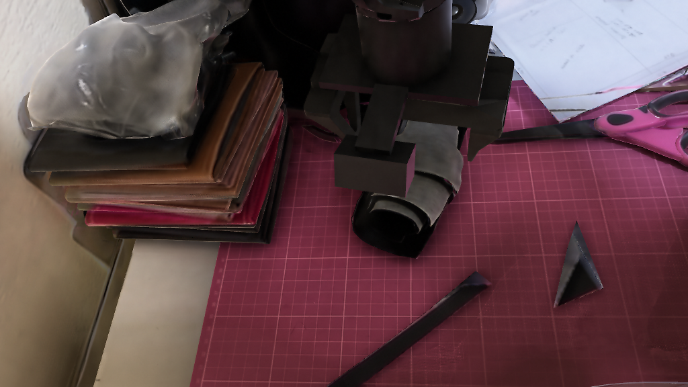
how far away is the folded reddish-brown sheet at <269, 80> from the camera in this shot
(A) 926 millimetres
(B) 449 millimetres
(B)
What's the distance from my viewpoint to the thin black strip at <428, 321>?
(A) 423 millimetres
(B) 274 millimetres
(A)
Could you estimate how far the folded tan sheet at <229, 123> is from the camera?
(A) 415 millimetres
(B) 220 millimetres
(A)
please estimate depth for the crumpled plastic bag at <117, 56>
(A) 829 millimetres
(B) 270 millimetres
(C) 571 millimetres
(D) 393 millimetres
(D)
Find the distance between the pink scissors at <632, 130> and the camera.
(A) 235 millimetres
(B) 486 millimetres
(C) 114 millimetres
(B)
